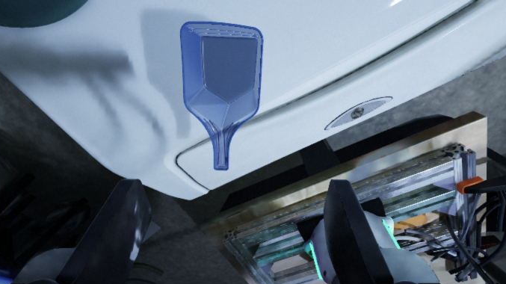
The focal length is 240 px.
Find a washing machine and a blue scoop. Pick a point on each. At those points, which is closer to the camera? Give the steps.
Washing machine: at (255, 141), depth ≈ 33.0 cm
Blue scoop: at (213, 78), depth ≈ 25.3 cm
Comparison: 25.3 < 33.0
Answer: blue scoop
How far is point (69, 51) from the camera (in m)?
0.239
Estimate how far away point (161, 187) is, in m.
0.384
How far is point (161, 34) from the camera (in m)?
0.231
